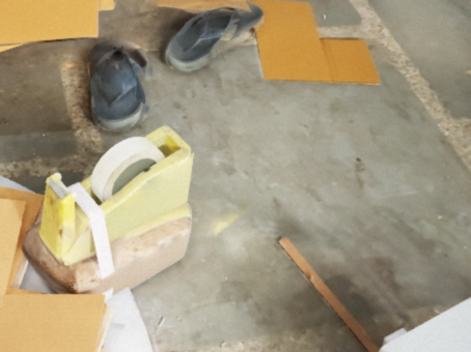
Of the two, the blue-grey slipper @ (182, 56) and the long orange-brown strip @ (320, 288), which one is farther back? Reply in plain English. Looks like the blue-grey slipper.
I'd like the distance from the camera to the sheet @ (343, 58). Reply in plain English. Close to 152 cm.
Is the yellow tape dispenser small enough across to fit a 20 cm opening? True or false? False.
